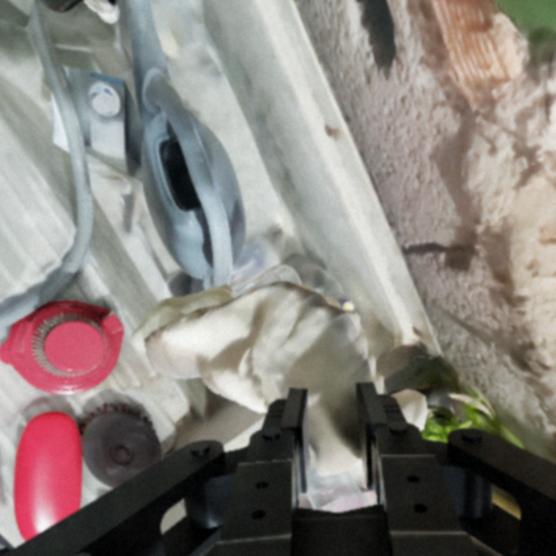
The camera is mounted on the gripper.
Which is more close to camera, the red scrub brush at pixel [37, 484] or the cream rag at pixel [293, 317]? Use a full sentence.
Between the red scrub brush at pixel [37, 484] and the cream rag at pixel [293, 317], the lens is nearest to the cream rag.

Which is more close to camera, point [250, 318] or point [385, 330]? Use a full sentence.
Between point [250, 318] and point [385, 330], the lens is nearest to point [250, 318].

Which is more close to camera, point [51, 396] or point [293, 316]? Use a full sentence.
Between point [51, 396] and point [293, 316], the lens is nearest to point [293, 316].

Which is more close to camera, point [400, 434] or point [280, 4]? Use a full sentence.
Between point [400, 434] and point [280, 4], the lens is nearest to point [400, 434].

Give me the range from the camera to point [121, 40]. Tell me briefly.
The camera depth at point [121, 40] is 60.2 cm.

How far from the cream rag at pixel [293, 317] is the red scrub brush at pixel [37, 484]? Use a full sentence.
Going straight from the red scrub brush at pixel [37, 484] to the cream rag at pixel [293, 317] covers 37.9 cm.

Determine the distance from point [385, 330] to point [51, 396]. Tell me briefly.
Point [385, 330] and point [51, 396] are 38.1 cm apart.

